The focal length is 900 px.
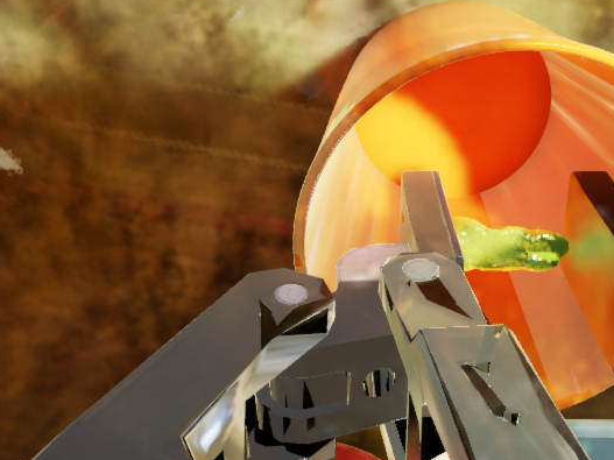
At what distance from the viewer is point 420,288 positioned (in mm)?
122

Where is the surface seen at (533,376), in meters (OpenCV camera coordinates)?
(0.024, 0.016, 0.096)

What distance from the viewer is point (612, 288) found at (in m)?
0.143

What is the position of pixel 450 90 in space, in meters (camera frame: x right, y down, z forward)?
(0.037, -0.036, 0.230)

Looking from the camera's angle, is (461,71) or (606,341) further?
(461,71)

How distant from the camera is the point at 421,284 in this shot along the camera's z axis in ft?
0.404

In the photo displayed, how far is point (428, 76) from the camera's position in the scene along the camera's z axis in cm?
22.9

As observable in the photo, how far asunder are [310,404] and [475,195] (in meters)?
0.131

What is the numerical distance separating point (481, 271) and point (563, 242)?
49 millimetres

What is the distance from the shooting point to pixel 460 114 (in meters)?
0.233

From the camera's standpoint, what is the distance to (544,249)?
0.166 meters

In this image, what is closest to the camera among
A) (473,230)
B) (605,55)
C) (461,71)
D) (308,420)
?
(308,420)

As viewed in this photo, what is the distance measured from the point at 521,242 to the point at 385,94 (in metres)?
0.042

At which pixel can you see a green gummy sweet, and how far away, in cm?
(491, 256), 16.9 cm

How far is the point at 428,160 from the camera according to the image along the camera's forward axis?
239 millimetres

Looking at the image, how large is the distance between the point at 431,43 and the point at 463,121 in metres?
0.075

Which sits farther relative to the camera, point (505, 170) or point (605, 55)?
point (505, 170)

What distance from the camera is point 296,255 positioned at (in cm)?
16.0
